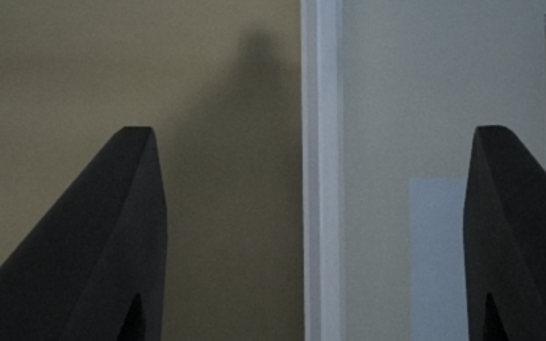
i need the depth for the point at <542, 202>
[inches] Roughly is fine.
3 inches

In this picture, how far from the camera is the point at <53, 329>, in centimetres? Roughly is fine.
7 centimetres

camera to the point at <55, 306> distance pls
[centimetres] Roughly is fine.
7 centimetres

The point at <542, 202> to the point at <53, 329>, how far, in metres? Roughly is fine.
0.04 metres

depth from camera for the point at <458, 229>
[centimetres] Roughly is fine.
15 centimetres

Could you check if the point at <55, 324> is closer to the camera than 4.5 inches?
Yes

